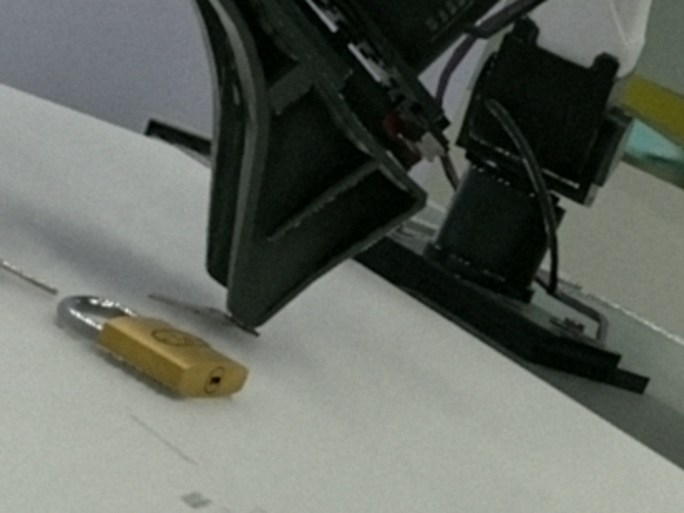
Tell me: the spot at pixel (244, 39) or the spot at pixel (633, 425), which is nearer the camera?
spot at pixel (244, 39)
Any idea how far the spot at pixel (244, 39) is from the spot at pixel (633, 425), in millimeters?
357
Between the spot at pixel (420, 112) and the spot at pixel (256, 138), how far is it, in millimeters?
69
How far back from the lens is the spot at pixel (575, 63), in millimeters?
833
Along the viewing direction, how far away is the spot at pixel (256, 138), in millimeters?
521
